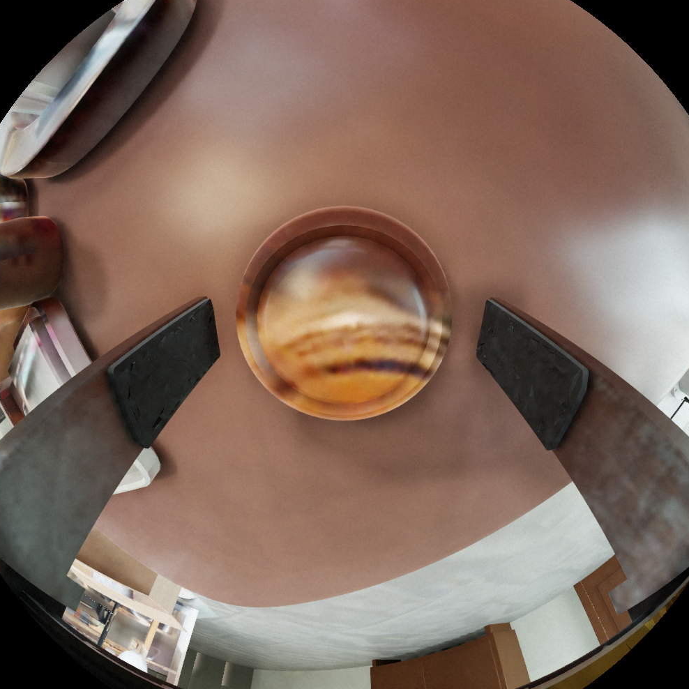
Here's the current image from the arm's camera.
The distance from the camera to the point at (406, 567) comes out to 18.3 centimeters.
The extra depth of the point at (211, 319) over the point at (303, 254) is 2.2 centimeters.
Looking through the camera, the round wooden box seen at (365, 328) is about 7.2 centimeters away.
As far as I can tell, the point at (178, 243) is 10.4 centimeters from the camera.
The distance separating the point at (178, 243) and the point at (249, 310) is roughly 6.5 centimeters.
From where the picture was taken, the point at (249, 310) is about 7.5 centimeters away.
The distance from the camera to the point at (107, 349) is 12.1 centimeters.
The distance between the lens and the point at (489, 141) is 8.8 centimeters.
